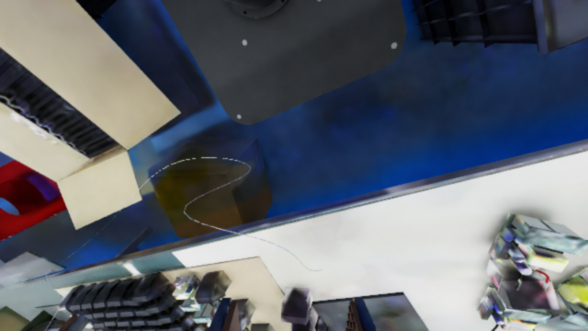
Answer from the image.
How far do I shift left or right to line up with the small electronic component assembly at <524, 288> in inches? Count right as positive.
9.4
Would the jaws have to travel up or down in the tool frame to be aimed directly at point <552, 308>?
down
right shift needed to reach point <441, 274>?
Yes
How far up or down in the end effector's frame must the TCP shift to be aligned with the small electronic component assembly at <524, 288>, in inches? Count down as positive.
3.4
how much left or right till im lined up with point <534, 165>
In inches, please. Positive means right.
8.7
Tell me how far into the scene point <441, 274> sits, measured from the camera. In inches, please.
11.5
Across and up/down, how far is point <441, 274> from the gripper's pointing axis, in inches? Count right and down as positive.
(7.5, 4.6)
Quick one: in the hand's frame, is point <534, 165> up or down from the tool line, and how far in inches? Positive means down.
-1.7
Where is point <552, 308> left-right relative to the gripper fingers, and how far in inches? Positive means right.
10.1
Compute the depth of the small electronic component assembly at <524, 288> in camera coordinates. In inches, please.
9.2
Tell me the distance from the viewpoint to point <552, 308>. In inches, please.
8.8
